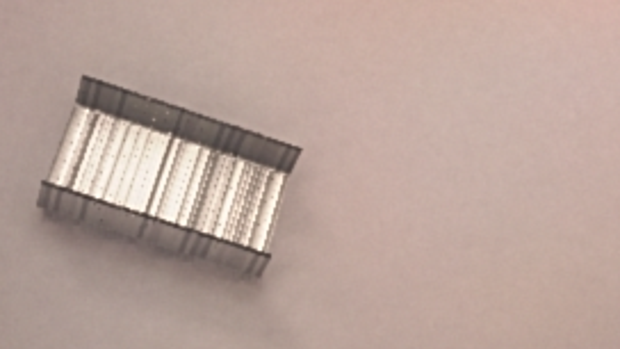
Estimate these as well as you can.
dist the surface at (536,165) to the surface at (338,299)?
2.9 centimeters.

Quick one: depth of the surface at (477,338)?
17.6 centimeters.

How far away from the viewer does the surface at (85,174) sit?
17.2 centimeters.

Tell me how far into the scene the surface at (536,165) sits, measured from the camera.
18.5 centimeters.

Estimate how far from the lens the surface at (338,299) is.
17.4 centimeters.

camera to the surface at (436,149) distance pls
18.4 centimeters.

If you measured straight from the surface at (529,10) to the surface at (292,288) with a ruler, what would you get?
4.6 centimeters.

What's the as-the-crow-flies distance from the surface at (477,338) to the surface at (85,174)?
4.4 centimeters.

